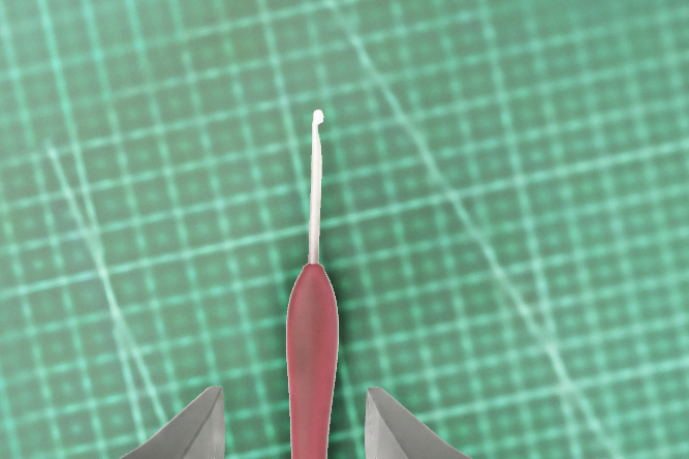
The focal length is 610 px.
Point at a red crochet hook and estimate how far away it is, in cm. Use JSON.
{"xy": [309, 310], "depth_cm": 13.5}
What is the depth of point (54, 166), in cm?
14.3
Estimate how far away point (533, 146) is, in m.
0.14
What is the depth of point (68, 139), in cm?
14.3
